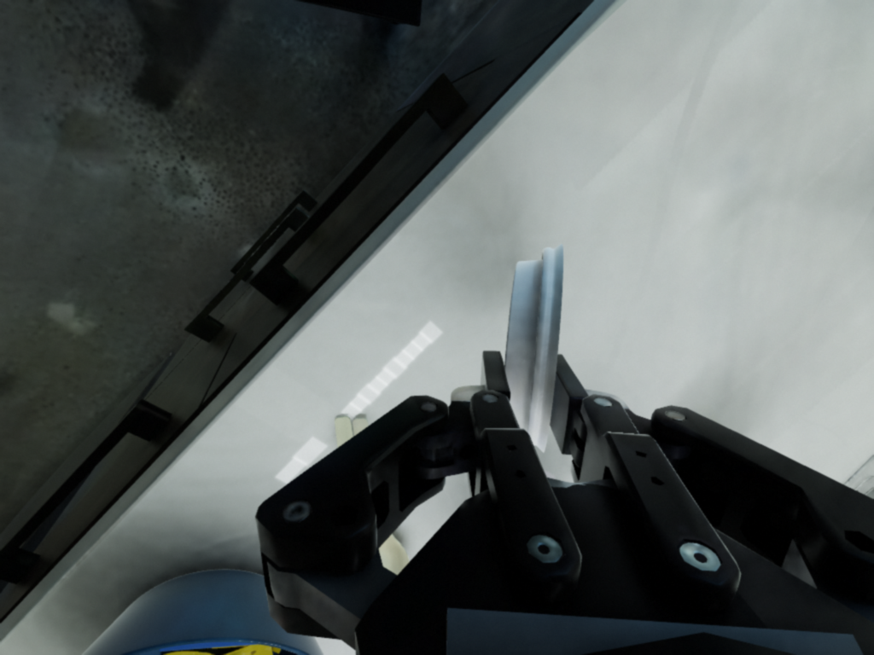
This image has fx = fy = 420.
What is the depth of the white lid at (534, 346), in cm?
16.2
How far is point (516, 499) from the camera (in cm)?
7.9
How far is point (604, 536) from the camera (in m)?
0.080
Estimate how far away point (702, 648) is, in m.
0.037
